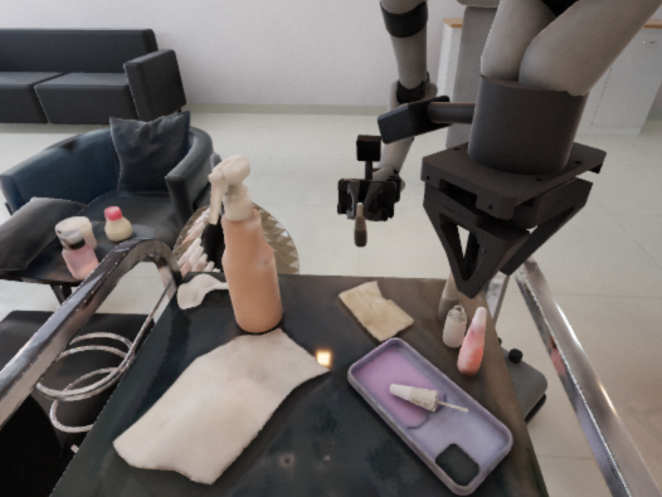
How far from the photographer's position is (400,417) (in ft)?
1.24

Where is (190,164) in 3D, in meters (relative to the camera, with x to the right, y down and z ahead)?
(-0.481, -0.291, 1.374)

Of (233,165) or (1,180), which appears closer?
(233,165)

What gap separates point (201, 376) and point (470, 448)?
0.874 ft

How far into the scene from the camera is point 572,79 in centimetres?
18.4

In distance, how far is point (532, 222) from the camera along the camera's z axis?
217 mm

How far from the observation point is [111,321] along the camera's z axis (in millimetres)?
1160

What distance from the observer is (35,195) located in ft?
4.65

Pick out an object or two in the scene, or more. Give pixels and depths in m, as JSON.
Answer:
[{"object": "peach spray bottle", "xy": [242, 237], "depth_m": 0.400}, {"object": "white paper wipe", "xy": [189, 298], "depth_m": 0.522}, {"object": "pink bottle", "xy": [84, 259], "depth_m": 0.985}, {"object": "white paper towel", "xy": [246, 402], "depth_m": 0.379}, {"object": "black cushion", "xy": [154, 157], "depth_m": 1.601}, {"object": "lilac phone case", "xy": [431, 441], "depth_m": 0.358}]

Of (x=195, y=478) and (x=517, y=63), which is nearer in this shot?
(x=517, y=63)

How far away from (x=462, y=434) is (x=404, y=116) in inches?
11.21

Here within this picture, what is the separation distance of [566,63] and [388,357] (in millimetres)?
330

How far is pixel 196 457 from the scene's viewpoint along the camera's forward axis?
0.34m

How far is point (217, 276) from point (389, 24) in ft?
1.91

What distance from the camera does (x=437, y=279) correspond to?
537 mm

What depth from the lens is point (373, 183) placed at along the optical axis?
0.67 m

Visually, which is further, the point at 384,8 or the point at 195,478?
the point at 384,8

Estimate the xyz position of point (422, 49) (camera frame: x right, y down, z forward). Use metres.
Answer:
(0.194, -0.423, 0.823)
